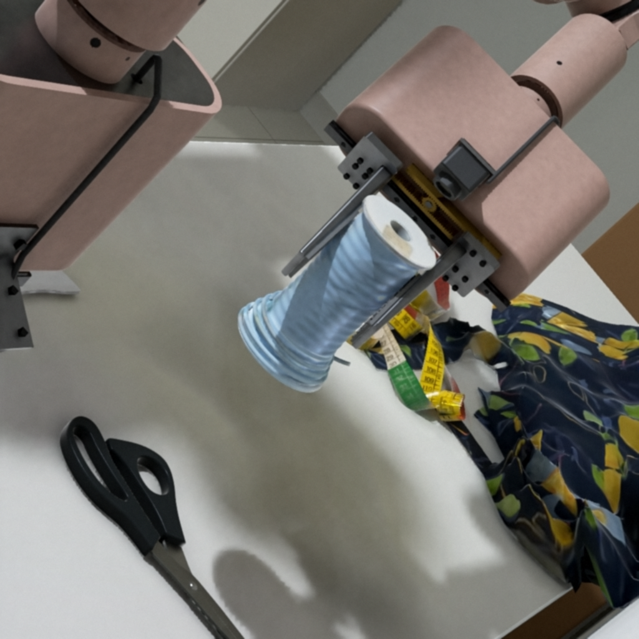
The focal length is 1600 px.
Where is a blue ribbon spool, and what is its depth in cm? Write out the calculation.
Position in the image: (298, 338)
Opposite edges: (262, 366), (418, 226)
Apparent span = √((418 - 262)² + (366 - 226)²) = 210 px
Actual span ≈ 11.8 cm
Depth = focal length · actual span / apparent span = 1600 · 11.8 / 210 = 89.9 cm
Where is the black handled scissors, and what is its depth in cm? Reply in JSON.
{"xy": [145, 515], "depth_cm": 96.2}
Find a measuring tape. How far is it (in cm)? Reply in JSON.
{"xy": [431, 376], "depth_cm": 139.6}
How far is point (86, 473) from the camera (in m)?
0.949
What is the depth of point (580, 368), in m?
1.594
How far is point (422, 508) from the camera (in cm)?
123.9
